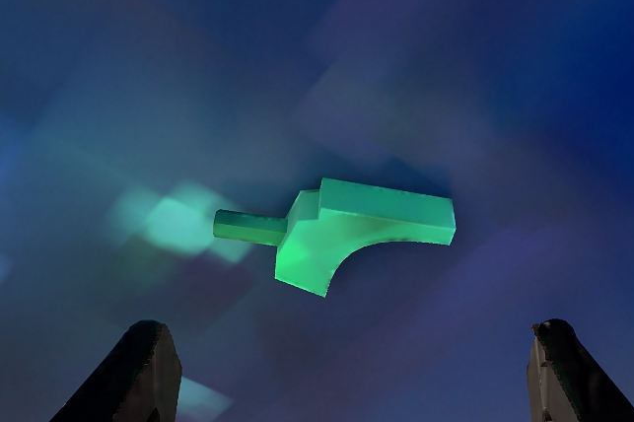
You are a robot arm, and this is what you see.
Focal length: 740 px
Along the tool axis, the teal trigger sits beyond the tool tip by 2 centimetres.
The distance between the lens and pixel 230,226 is 14 centimetres.
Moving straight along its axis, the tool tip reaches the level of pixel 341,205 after 2 centimetres.
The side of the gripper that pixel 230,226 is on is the left.
